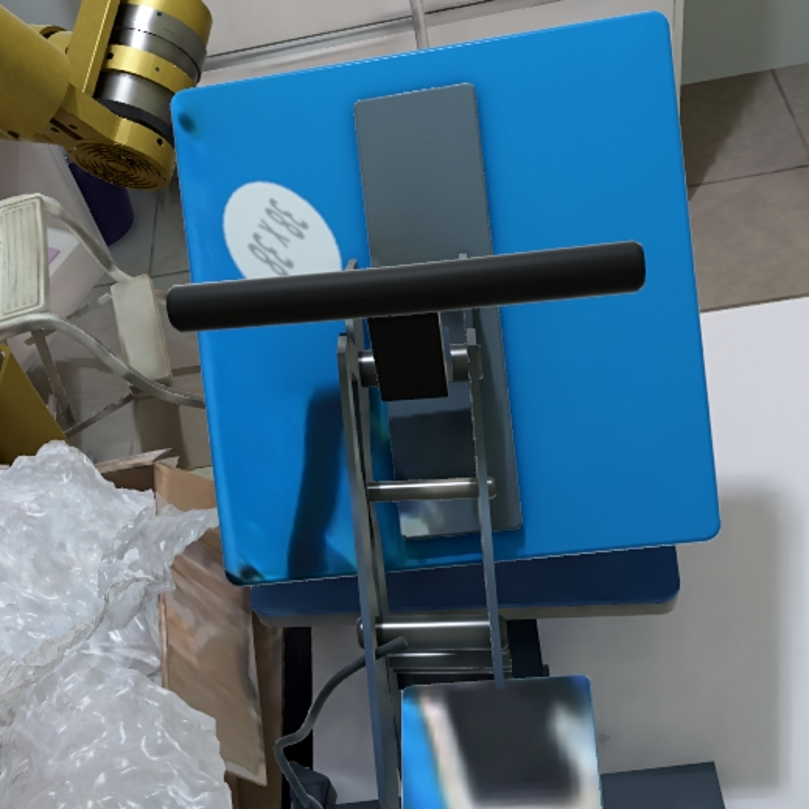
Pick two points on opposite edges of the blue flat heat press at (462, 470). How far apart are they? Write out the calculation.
Actual size ≈ 39.1 cm
Endpoints: (216, 496), (712, 445)
Size in pixels = √((712 - 216)² + (496 - 445)²) = 499 px
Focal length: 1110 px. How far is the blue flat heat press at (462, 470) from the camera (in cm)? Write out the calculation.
Distance from the camera = focal length · actual size / size in pixels = 1110 · 39.1 / 499 = 87.0 cm
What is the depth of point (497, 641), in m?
0.719
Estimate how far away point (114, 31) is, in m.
0.957
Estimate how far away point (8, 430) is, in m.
1.467
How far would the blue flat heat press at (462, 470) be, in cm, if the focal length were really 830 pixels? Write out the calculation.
Distance from the camera = focal length · actual size / size in pixels = 830 · 39.1 / 499 = 65.0 cm
